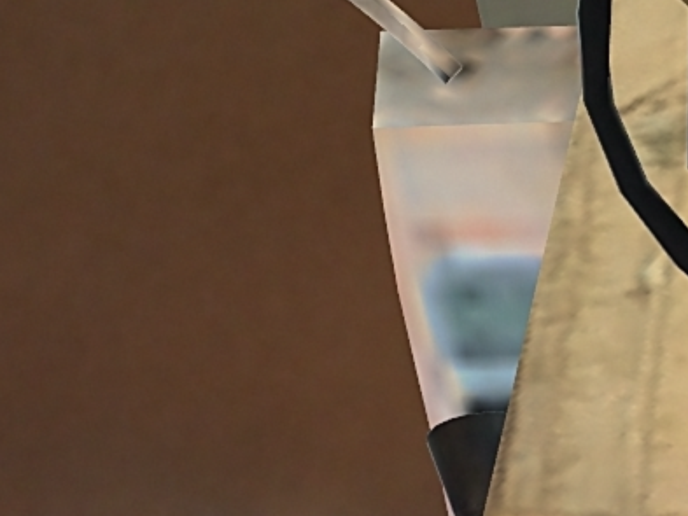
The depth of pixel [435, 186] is 1.109 m.
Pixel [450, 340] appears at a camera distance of 1.147 m.
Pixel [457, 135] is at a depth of 1.096 m.
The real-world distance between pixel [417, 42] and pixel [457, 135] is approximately 0.024 m.
